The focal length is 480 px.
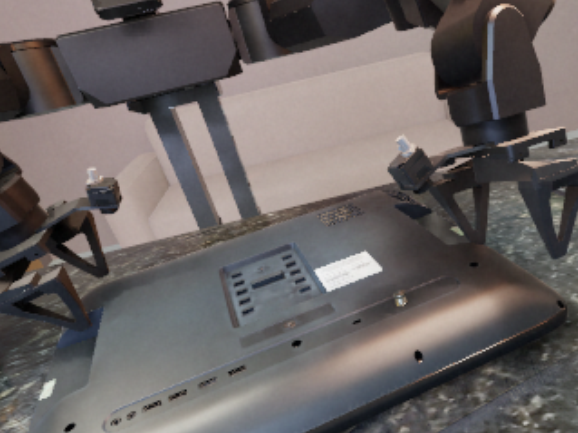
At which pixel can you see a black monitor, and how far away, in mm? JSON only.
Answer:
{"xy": [383, 294], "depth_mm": 410}

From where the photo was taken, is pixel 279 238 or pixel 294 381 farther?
pixel 279 238

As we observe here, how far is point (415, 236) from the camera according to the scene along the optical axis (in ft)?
1.595

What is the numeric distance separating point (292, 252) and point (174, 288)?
12.9 cm

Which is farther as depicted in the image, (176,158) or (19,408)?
(176,158)

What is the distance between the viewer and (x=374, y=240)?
0.505 meters

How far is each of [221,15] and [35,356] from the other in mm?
591

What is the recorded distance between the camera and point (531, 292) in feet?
1.213

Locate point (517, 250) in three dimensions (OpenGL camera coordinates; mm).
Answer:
(253, -37, -491)

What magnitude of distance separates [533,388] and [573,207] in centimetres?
14.8

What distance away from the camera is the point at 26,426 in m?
0.474

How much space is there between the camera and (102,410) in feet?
1.260

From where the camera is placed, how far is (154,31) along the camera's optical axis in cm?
87.5

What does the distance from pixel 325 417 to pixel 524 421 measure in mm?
144

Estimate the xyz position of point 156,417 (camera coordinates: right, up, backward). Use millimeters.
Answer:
(-92, -147, -359)

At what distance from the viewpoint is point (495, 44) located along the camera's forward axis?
13.80 inches

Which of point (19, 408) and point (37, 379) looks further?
point (37, 379)

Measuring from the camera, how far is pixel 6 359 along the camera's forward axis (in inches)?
23.80
